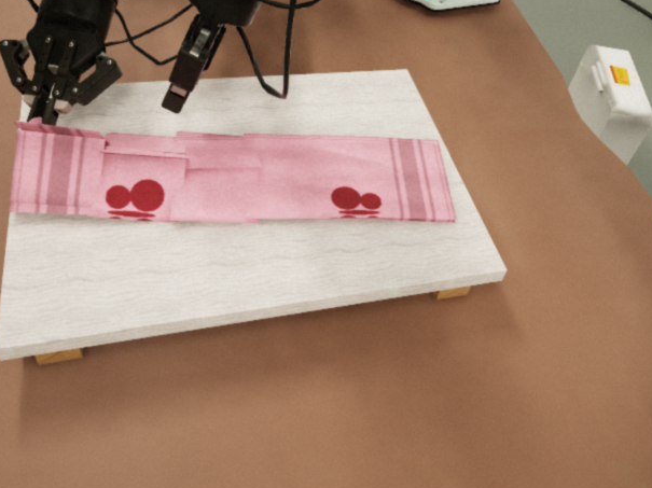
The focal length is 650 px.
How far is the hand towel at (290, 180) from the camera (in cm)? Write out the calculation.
Actual size ≈ 47.0 cm
Edge pixels: (14, 165), (449, 189)
Apparent size = √((449 - 14)² + (189 - 165)²) = 436 px
Depth = focal length × actual size / apparent size = 650 × 47.0 / 436 = 70.1 cm
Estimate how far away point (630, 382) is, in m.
0.731
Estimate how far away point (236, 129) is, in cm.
80.7
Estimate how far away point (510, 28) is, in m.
1.213
